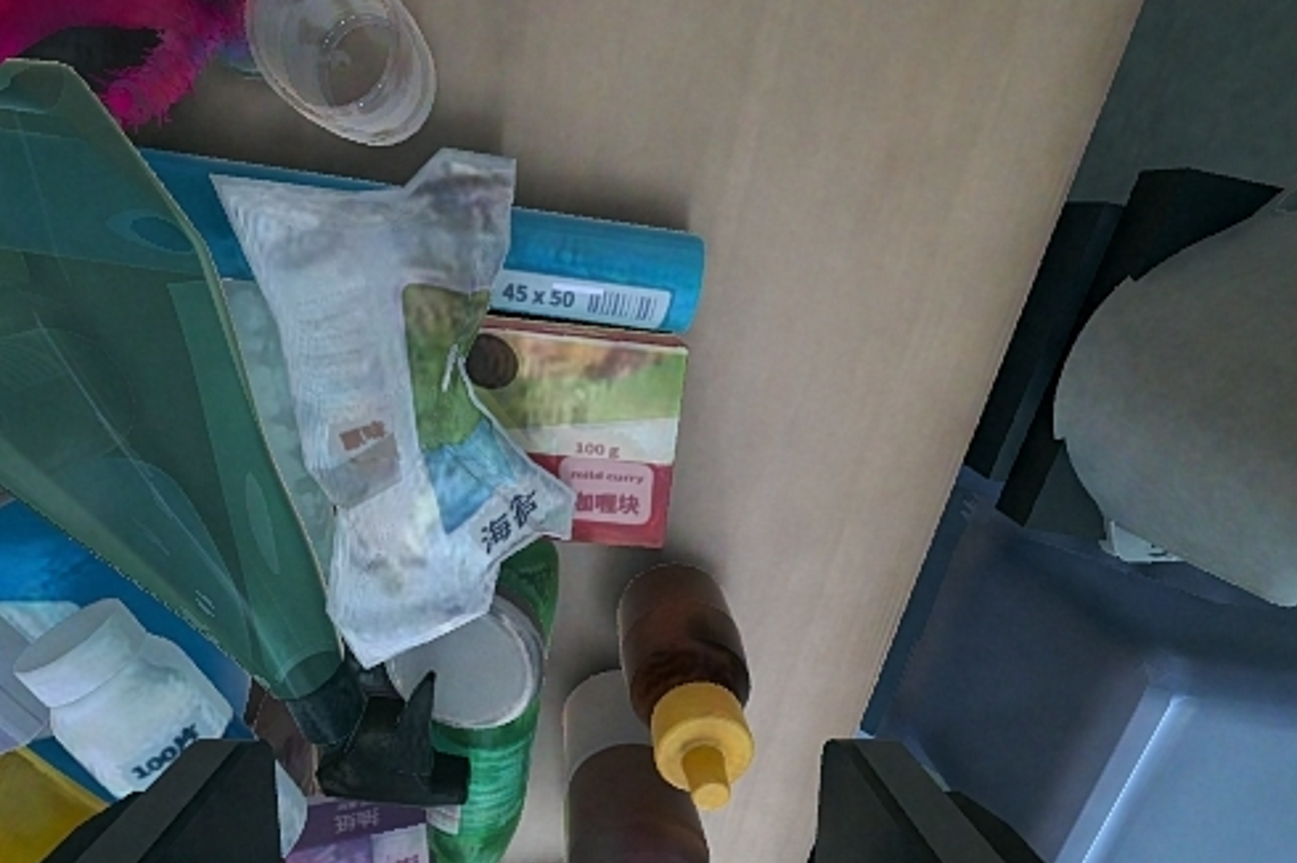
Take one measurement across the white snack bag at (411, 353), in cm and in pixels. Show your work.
Real span ≈ 17.0 cm
Edges: (368, 191), (482, 613)
Apparent span = √((482 - 368)² + (613 - 191)²) = 437 px
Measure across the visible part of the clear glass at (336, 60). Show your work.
Real span ≈ 6.6 cm
Edges: (254, 60), (434, 60)
Apparent span = 434 - 254 = 180 px
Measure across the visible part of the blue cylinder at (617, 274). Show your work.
Real span ≈ 7.9 cm
Edges: (505, 258), (700, 286)
Apparent span = √((700 - 505)² + (286 - 258)²) = 197 px
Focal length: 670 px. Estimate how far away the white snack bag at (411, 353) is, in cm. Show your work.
Distance from the camera = focal length × real span / apparent span = 670 × 17.0 / 437 = 26.1 cm
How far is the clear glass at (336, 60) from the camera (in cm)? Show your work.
Distance from the camera = focal length × real span / apparent span = 670 × 6.6 / 180 = 24.6 cm
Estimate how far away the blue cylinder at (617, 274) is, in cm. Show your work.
Distance from the camera = focal length × real span / apparent span = 670 × 7.9 / 197 = 26.9 cm
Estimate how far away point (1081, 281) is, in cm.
31.9
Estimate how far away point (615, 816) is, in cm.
28.8
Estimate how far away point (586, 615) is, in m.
0.374
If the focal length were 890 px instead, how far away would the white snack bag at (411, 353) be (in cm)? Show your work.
Distance from the camera = focal length × real span / apparent span = 890 × 17.0 / 437 = 34.6 cm
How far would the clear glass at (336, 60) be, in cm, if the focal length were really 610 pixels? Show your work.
Distance from the camera = focal length × real span / apparent span = 610 × 6.6 / 180 = 22.4 cm
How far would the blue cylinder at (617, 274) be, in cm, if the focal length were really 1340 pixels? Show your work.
Distance from the camera = focal length × real span / apparent span = 1340 × 7.9 / 197 = 53.7 cm
